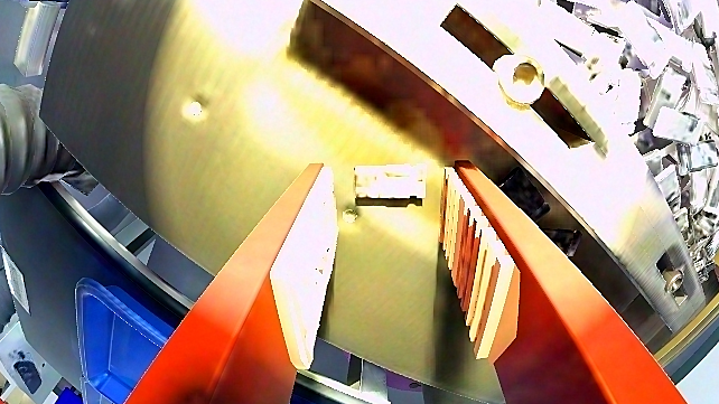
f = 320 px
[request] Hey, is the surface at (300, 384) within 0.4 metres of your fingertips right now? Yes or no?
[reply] yes
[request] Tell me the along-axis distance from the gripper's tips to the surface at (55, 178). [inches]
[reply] 3.1 inches
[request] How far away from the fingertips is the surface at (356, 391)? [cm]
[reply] 27.0 centimetres
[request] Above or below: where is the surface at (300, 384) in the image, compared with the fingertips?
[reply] below
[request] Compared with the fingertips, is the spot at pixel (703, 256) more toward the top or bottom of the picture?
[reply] bottom
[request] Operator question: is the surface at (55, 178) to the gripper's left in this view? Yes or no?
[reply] yes
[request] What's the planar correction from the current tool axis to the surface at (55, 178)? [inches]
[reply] left 10.7 inches / down 1.0 inches
